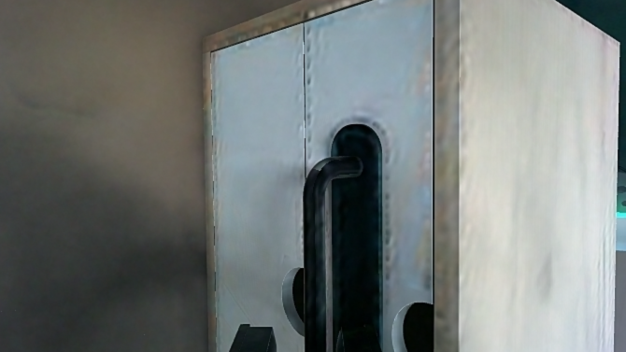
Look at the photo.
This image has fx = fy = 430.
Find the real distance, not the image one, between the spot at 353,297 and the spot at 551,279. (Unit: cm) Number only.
12.2
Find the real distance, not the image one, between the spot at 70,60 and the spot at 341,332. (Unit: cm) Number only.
22.3
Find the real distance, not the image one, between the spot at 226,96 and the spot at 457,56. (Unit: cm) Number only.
17.4
